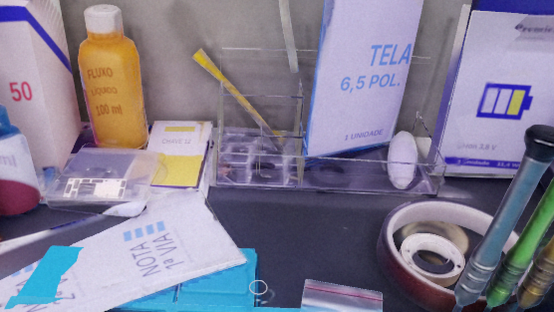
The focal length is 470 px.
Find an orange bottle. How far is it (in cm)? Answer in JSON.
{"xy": [110, 120], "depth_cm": 34.5}
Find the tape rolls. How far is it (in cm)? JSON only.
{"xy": [411, 286], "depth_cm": 26.3}
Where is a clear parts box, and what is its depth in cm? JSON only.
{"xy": [91, 181], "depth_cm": 32.4}
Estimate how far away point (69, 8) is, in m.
0.342
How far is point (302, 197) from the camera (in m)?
0.336
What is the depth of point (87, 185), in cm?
32.0
